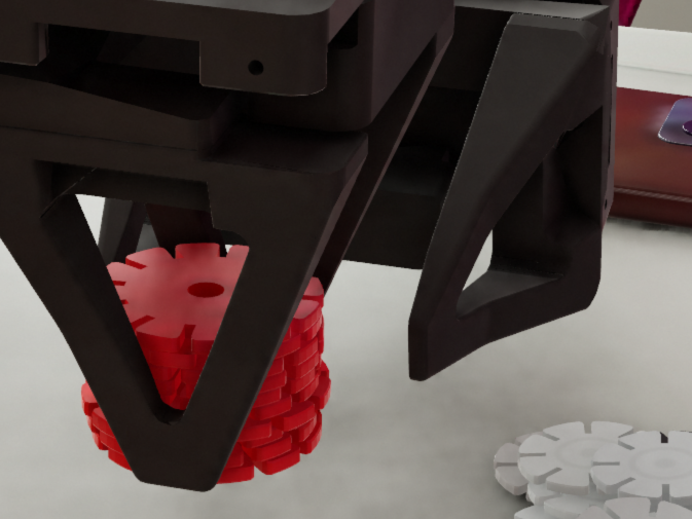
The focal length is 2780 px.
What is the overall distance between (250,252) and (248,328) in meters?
0.018

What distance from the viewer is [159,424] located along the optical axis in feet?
1.593

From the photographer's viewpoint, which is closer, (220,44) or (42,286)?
(220,44)

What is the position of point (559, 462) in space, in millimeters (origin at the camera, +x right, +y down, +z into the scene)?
(47, 44, 605)

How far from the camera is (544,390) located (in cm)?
65.7

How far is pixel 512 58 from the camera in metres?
0.562

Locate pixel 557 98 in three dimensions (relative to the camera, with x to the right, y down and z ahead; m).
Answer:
(0.042, -0.032, 0.556)

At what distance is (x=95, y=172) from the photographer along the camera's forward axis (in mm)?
460

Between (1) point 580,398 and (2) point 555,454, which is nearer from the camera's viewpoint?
(2) point 555,454

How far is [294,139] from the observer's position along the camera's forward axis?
1.482ft

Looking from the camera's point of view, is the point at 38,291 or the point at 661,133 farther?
the point at 661,133

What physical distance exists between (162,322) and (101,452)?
0.139 m

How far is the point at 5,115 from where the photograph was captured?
450 mm

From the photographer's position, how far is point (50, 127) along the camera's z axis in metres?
0.448

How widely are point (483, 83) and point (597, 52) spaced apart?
1.19 inches

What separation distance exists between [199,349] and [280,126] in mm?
49

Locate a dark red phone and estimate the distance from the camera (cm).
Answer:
[685,158], 76.2 cm

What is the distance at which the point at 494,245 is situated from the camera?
0.587 m
